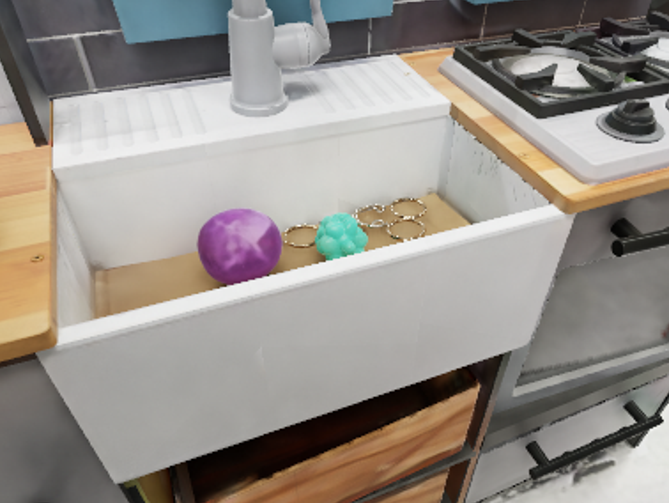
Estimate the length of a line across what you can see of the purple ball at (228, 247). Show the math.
Actual span ≈ 6.6 cm
Edges: (198, 256), (281, 233)
Span in pixels = sqrt((281 - 198)^2 + (256 - 233)^2) = 86 px
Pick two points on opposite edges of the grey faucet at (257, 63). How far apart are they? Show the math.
Actual span ≈ 7.5 cm
Edges: (257, 17), (259, 116)
Span in pixels = sqrt((259 - 257)^2 + (116 - 17)^2) = 99 px
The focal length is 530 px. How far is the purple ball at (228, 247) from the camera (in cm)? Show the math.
Distance = focal length * actual span / span in pixels = 530 * 6.6 / 86 = 40.7 cm
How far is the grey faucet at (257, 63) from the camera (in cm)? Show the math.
Distance = focal length * actual span / span in pixels = 530 * 7.5 / 99 = 40.2 cm
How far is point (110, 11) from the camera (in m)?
0.435
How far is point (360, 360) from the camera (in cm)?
39.4
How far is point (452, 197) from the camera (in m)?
0.515
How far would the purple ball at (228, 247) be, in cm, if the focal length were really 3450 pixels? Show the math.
Distance = focal length * actual span / span in pixels = 3450 * 6.6 / 86 = 264.8 cm
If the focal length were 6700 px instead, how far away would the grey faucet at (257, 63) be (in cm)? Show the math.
Distance = focal length * actual span / span in pixels = 6700 * 7.5 / 99 = 507.6 cm
